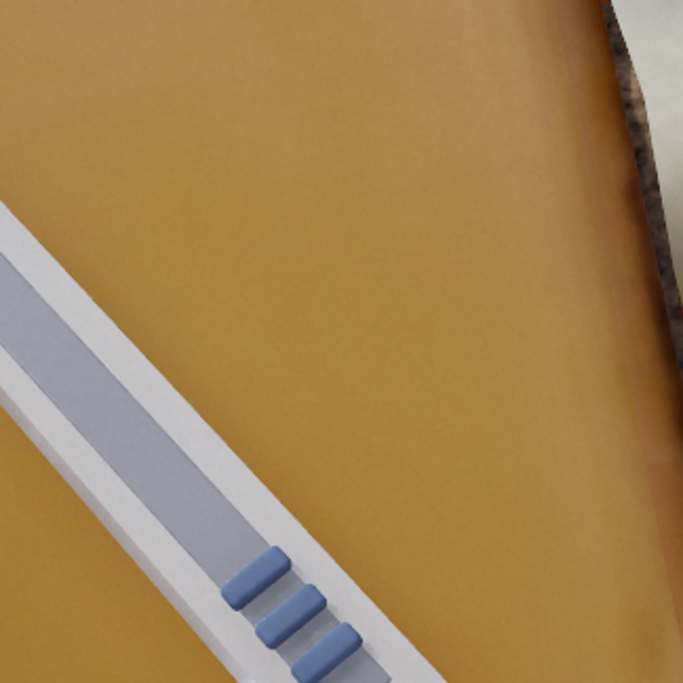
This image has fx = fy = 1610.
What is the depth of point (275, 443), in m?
0.232
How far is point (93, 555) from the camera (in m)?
0.223
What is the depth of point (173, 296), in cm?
24.0
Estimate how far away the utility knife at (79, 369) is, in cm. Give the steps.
True size ≈ 1.9 cm
Edges: (19, 426), (121, 331)
Size in the image = √((121 − 19)² + (426 − 331)²) = 139 px
Depth = focal length × true size ÷ size in the image = 1610 × 1.9 ÷ 139 = 22.0 cm
